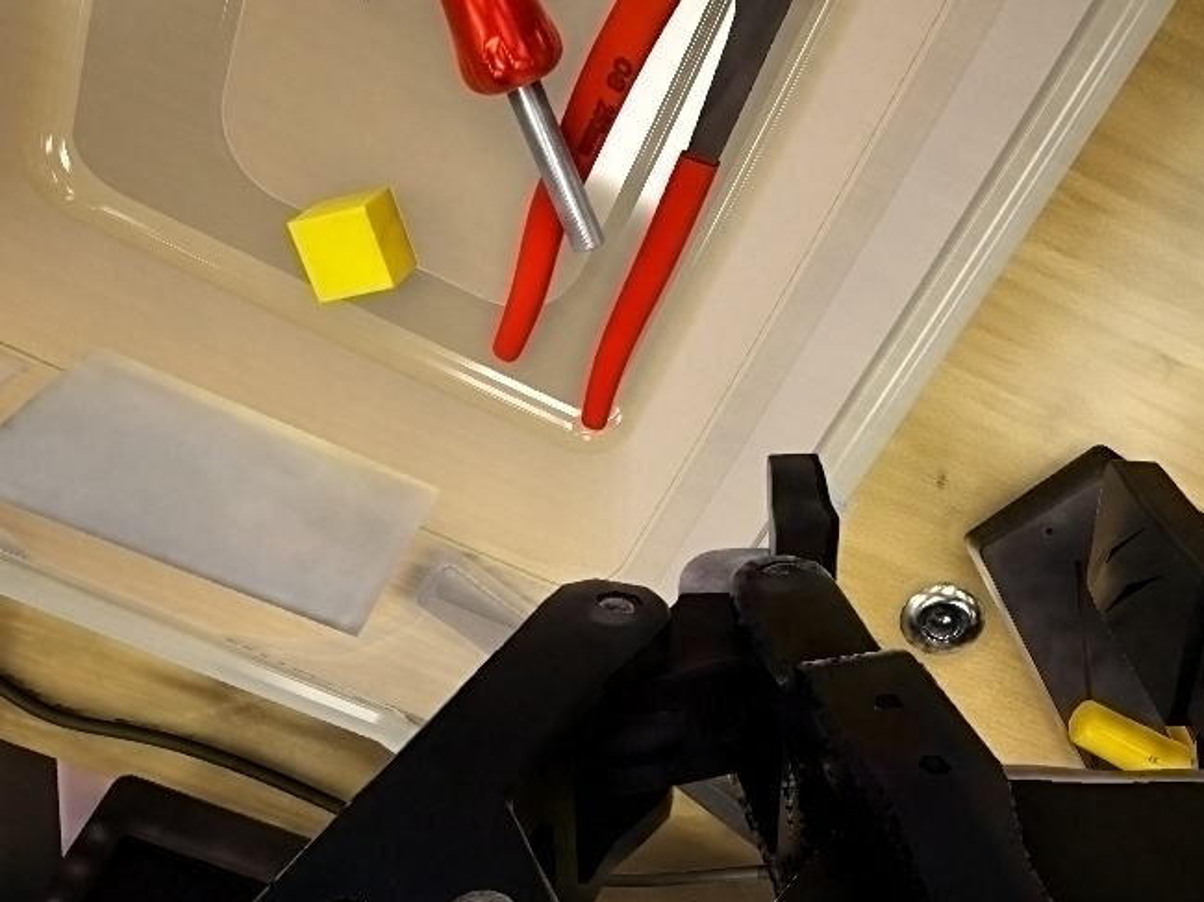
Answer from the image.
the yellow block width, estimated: 3.3 cm
